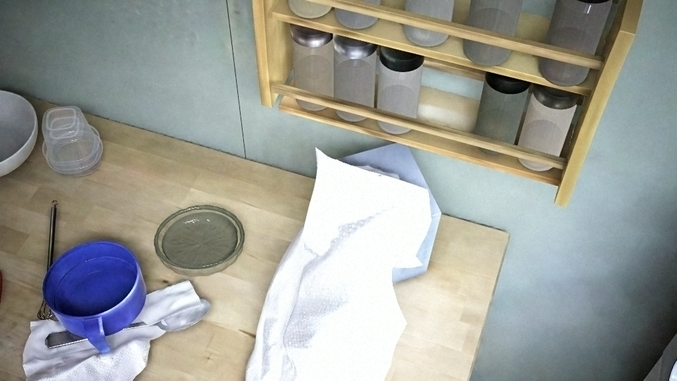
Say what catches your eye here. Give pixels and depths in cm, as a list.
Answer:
- clear plastic containers (63, 143): 99.0 cm
- deep blue bowl (94, 284): 93.0 cm
- small round dish (195, 243): 96.4 cm

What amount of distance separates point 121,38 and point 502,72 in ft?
1.649

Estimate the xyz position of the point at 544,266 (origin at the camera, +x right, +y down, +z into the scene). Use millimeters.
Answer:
(272, 101, 1035)

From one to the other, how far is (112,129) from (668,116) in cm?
71.3

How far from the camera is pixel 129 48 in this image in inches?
38.39

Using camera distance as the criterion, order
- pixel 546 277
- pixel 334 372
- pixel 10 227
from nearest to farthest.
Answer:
pixel 334 372 < pixel 10 227 < pixel 546 277

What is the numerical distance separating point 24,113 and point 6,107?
0.031 m

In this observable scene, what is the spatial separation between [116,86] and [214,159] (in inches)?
6.40

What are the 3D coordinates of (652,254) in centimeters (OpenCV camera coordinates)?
(37.8, 7.8, 94.5)

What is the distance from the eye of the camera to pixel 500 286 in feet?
3.629

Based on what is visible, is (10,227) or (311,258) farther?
(10,227)

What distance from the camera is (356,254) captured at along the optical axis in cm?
79.9

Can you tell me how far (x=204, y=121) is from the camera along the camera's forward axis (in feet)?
3.410

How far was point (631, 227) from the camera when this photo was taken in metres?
0.920

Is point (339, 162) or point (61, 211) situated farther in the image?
point (61, 211)

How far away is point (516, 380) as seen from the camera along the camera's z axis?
1.301 meters

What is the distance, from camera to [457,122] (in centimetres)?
81.8

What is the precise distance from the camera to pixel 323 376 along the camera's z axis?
2.619 feet
